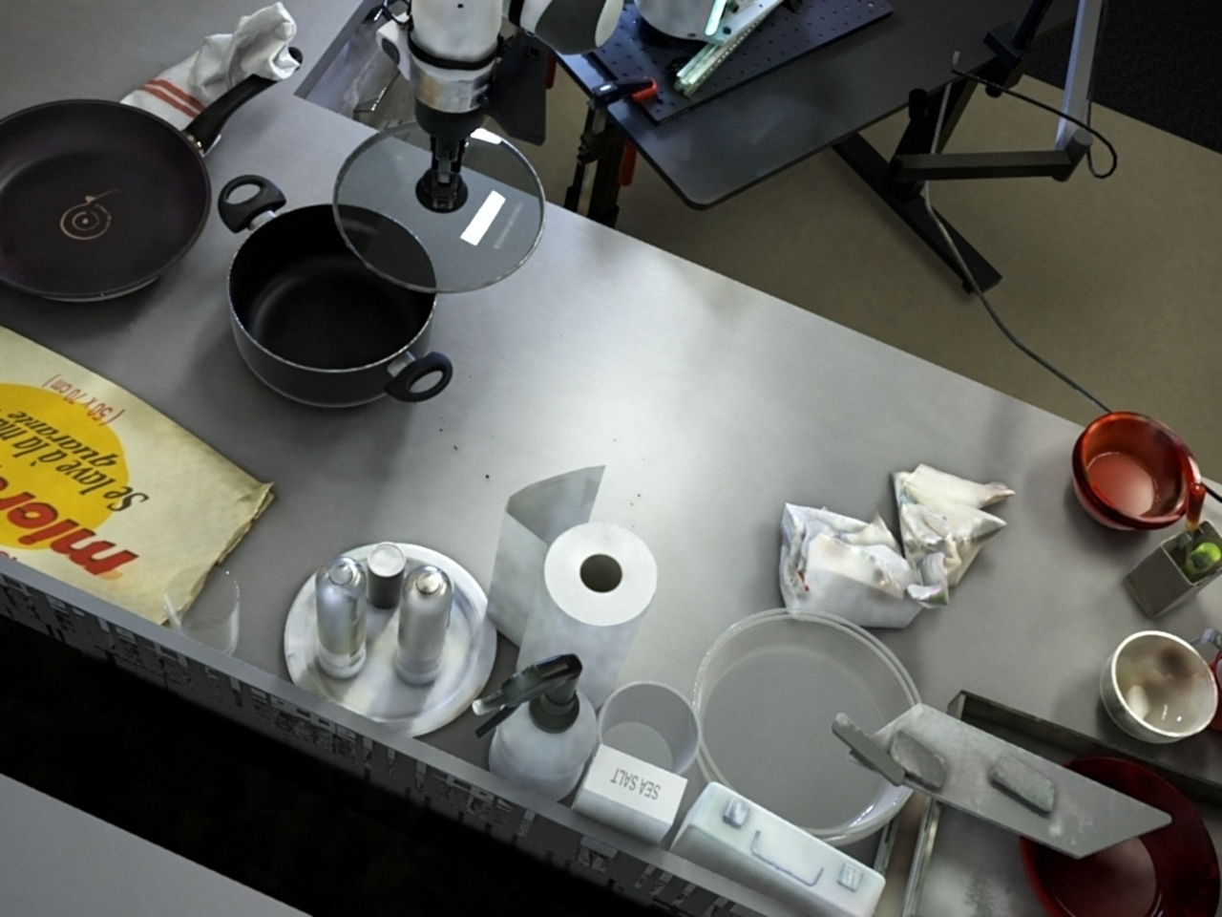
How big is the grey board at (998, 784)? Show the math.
Real size ≈ 32.0 cm
Edges: (838, 713), (1123, 841)
Size in pixels = √((1123 - 838)² + (841 - 713)²) = 312 px
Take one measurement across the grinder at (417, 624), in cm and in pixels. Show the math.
Real size ≈ 4.8 cm
Edges: (399, 623), (446, 627)
Size in pixels = √((446 - 399)² + (627 - 623)²) = 47 px
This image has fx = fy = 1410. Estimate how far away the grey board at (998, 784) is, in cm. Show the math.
Depth = focal length · real size / size in pixels = 1410 · 32.0 / 312 = 144.6 cm
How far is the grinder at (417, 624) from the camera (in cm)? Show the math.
Depth = focal length · real size / size in pixels = 1410 · 4.8 / 47 = 144.0 cm
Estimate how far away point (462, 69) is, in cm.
139.1
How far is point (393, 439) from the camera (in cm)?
170.2
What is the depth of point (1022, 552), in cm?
176.2
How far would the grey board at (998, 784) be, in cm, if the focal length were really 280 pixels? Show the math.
Depth = focal length · real size / size in pixels = 280 · 32.0 / 312 = 28.7 cm
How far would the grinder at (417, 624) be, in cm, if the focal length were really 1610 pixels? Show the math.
Depth = focal length · real size / size in pixels = 1610 · 4.8 / 47 = 164.4 cm
